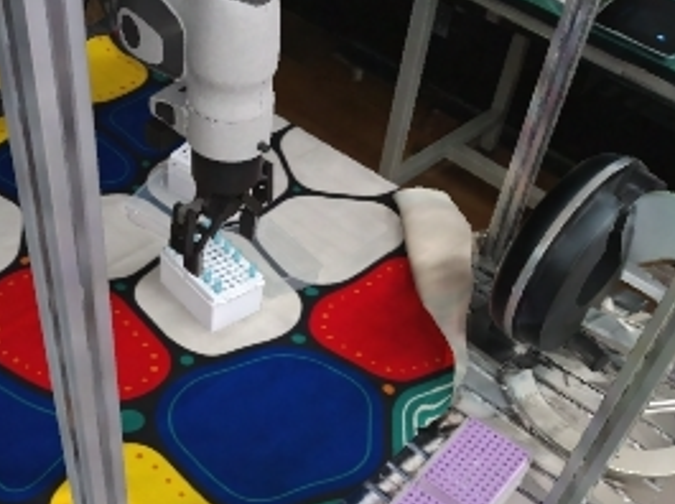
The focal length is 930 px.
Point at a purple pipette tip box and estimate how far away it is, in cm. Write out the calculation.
Location: (464, 464)
Opposite edges: (440, 446), (505, 501)
Apparent size = sqrt((505 - 440)^2 + (501 - 446)^2) = 85 px
True size: about 8.8 cm
Depth = focal length * true size / apparent size = 930 * 8.8 / 85 = 96.3 cm
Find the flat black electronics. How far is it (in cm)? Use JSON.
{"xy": [653, 29], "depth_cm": 177.5}
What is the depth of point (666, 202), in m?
1.00
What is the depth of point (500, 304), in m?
1.08
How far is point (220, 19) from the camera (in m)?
0.83
